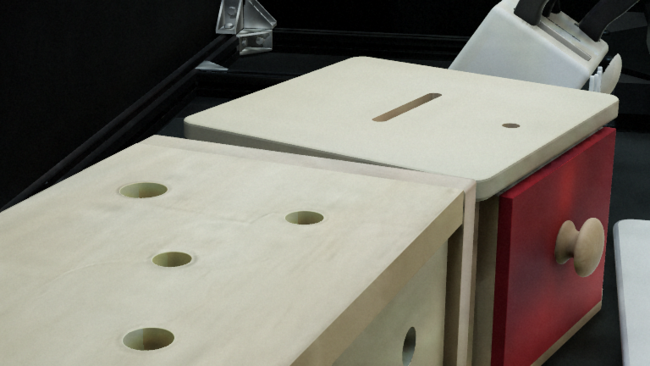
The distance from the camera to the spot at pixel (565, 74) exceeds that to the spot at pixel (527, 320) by 145 millimetres.
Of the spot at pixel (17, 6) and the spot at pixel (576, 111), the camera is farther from the spot at pixel (17, 6).
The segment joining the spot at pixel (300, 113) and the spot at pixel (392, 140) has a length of 56 millimetres.
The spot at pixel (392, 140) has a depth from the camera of 511 millimetres.
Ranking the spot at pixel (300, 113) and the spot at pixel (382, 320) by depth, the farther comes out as the spot at pixel (300, 113).
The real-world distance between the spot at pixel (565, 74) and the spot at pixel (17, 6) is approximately 315 millimetres.
